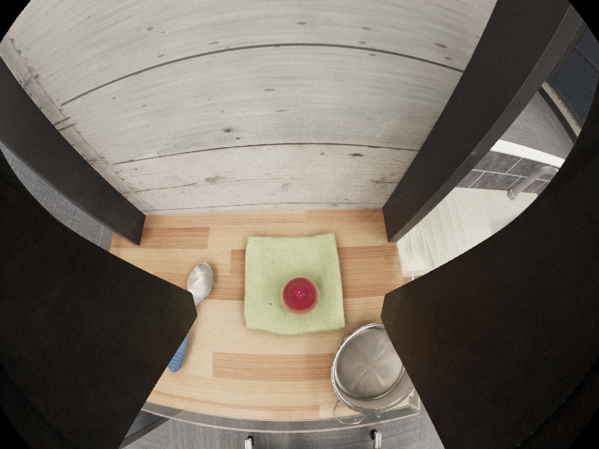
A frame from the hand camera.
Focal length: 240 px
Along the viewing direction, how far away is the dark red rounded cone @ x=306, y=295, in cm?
roughly 21.3 centimetres

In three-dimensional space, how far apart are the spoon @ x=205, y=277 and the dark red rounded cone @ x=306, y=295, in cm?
roughly 12.6 centimetres

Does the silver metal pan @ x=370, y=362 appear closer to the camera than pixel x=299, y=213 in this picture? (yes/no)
yes

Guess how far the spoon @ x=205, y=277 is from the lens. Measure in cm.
roughly 26.2 centimetres

